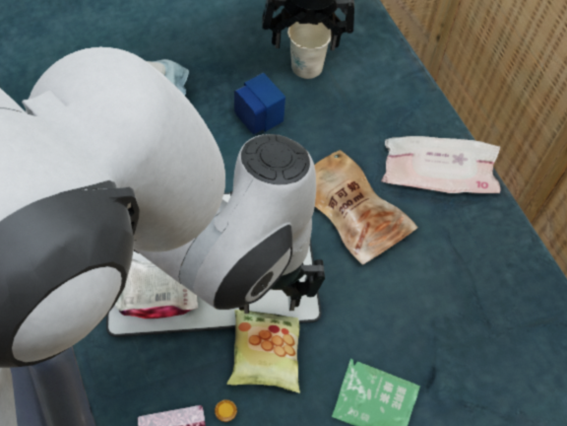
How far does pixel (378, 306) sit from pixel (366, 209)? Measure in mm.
Close to 153 millimetres.
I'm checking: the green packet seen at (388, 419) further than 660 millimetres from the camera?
yes
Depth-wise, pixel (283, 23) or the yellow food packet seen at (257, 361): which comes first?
Pretty sure it's the yellow food packet seen at (257, 361).
